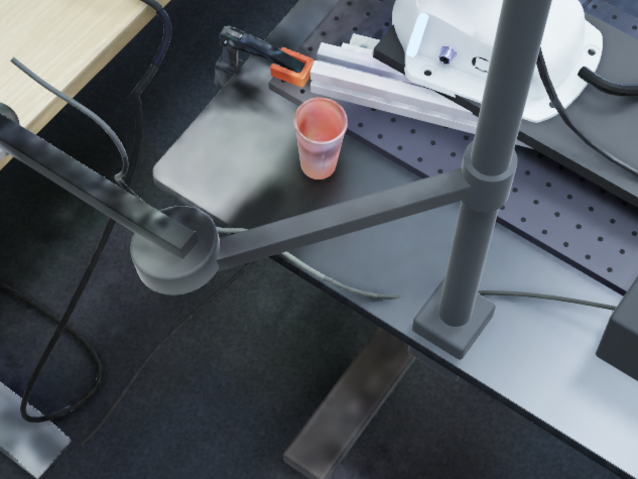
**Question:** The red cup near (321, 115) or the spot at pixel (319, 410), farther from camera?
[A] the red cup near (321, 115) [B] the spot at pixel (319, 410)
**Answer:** B

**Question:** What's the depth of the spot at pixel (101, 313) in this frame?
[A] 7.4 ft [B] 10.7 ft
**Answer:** A

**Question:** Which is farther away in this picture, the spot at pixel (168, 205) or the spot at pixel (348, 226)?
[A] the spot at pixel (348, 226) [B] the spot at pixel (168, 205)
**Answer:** B

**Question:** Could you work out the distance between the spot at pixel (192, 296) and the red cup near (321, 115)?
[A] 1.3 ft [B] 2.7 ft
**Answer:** B

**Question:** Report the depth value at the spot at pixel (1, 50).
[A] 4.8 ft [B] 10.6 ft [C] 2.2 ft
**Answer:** A

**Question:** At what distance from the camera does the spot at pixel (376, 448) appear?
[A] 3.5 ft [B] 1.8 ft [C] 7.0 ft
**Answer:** C

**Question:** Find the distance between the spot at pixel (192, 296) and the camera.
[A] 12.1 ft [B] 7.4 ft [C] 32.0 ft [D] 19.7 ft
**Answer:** B

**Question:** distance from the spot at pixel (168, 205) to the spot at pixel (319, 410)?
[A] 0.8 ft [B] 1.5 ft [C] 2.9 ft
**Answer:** B

